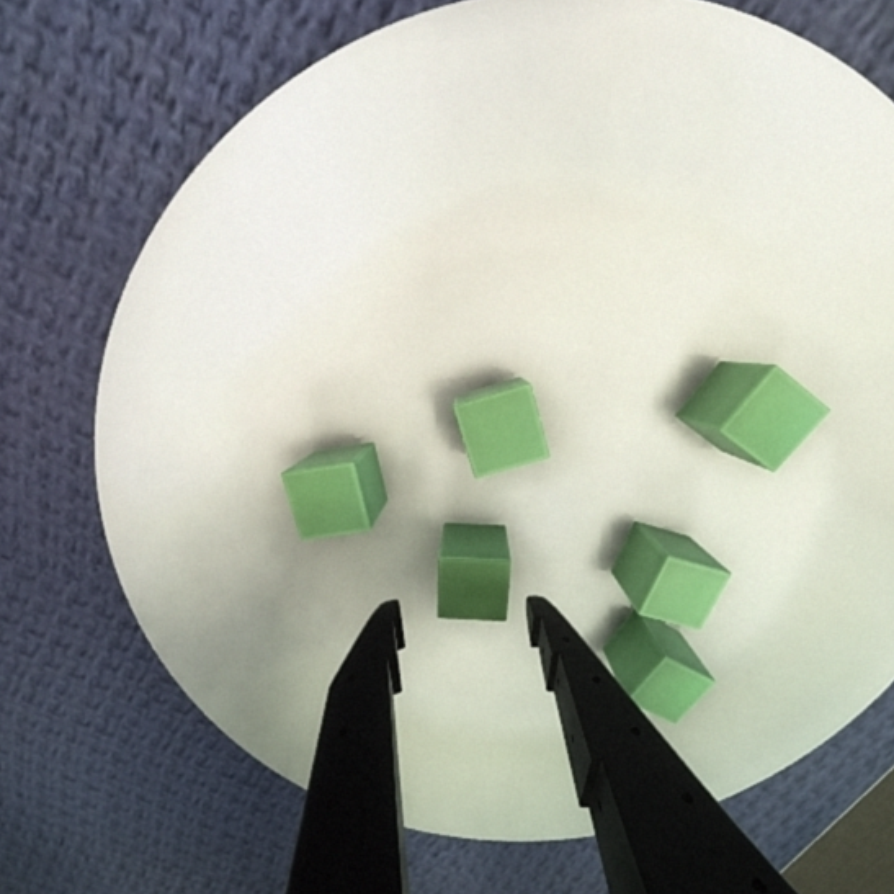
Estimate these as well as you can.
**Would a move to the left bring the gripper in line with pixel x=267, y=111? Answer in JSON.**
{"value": true}

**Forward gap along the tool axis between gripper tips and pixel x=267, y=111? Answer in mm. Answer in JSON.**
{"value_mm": 30}

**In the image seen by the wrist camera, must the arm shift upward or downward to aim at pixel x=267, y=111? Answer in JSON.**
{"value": "up"}

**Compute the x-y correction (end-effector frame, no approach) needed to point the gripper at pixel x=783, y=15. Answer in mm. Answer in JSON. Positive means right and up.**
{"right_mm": 74, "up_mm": 136}

